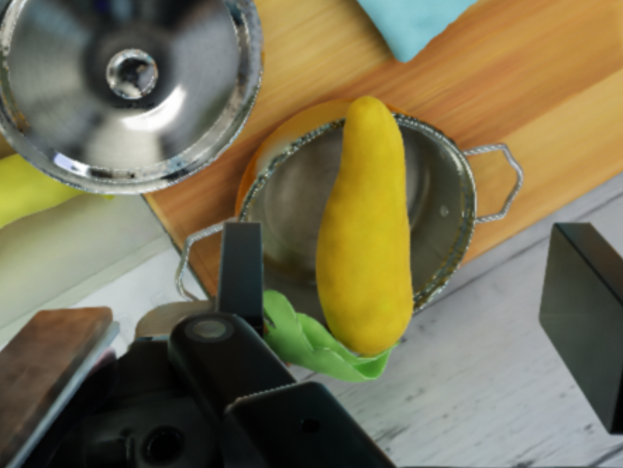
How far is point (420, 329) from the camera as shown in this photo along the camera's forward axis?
15.21 inches

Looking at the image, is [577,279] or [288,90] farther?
[288,90]

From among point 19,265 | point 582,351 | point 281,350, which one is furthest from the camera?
point 19,265

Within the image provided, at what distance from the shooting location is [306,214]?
1.187 ft

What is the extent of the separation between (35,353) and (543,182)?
322mm

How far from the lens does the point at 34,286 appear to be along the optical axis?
0.372 metres

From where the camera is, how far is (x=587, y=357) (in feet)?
0.494

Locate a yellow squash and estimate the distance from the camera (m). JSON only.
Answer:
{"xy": [354, 224], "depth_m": 0.314}

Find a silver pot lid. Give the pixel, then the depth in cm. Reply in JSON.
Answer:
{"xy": [140, 65], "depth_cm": 29.6}

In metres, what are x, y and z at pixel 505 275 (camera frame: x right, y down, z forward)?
(0.084, 0.018, 0.391)

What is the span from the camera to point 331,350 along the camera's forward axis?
0.328m

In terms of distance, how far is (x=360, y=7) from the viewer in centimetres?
32.8

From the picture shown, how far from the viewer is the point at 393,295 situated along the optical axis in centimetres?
33.0

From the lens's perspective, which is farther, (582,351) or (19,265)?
(19,265)

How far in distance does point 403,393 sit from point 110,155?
0.151 metres

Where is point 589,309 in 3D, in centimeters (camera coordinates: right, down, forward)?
(4.6, 1.2, 14.9)

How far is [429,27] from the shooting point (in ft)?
1.073

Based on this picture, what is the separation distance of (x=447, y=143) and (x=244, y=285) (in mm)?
207

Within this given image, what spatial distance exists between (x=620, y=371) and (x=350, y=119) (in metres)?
0.178
